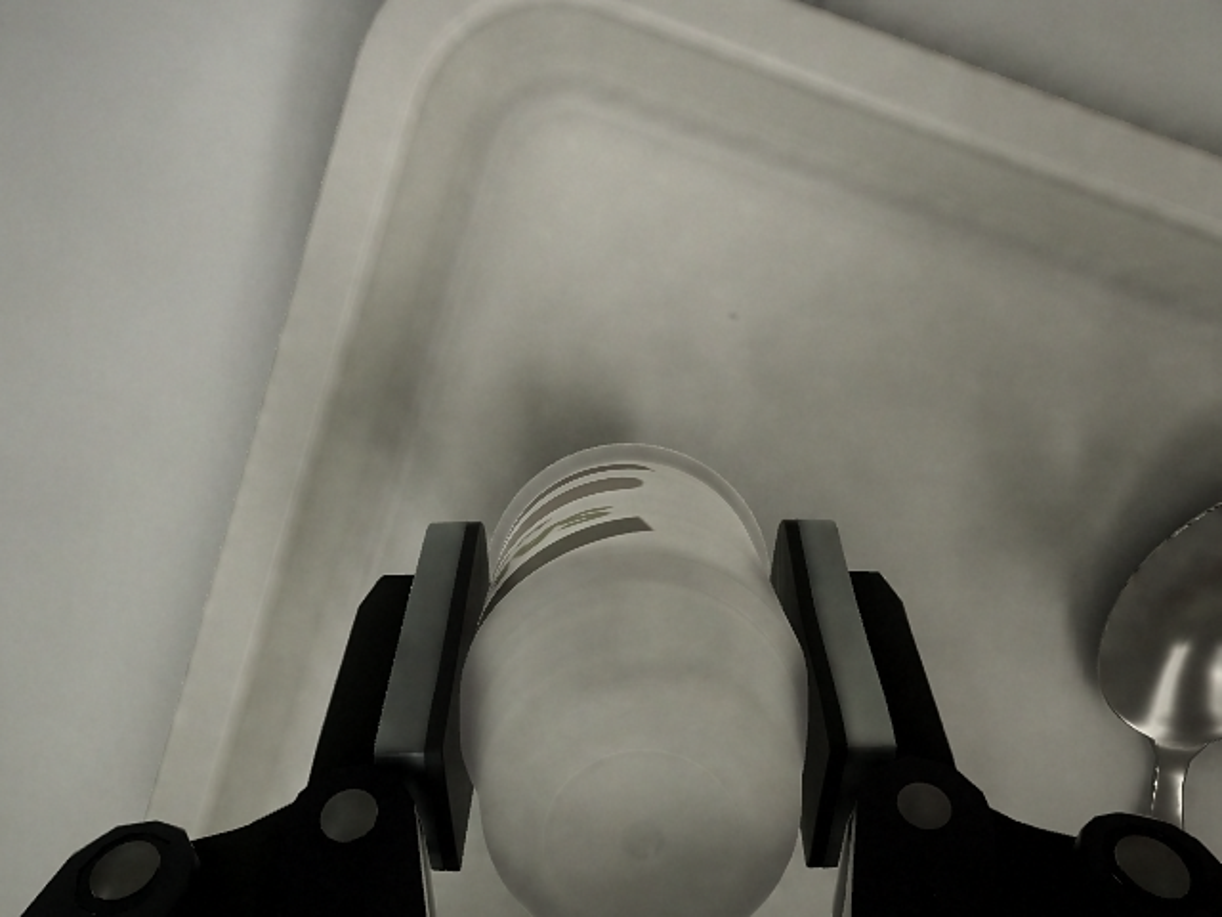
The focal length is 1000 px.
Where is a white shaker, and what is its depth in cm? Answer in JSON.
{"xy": [571, 755], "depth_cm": 8.6}
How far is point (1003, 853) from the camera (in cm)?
9.3
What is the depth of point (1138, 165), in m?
0.153
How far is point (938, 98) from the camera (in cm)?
15.1
